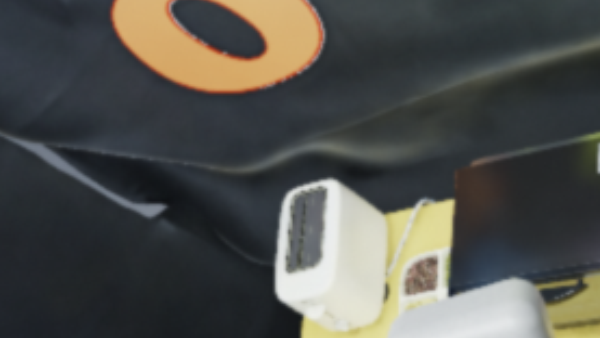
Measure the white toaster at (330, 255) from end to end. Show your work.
Real span ~ 26.6 cm
Opposite edges: (327, 329), (335, 179)
Span in pixels = sqrt((335 - 327)**2 + (329 - 179)**2) = 150 px
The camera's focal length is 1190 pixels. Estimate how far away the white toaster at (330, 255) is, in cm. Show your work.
Depth = focal length * real span / span in pixels = 1190 * 26.6 / 150 = 211.0 cm
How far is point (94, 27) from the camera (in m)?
1.869
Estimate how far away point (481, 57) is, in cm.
190.7
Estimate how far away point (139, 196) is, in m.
2.279
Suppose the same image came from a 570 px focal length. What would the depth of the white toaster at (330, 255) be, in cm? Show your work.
Depth = focal length * real span / span in pixels = 570 * 26.6 / 150 = 101.1 cm
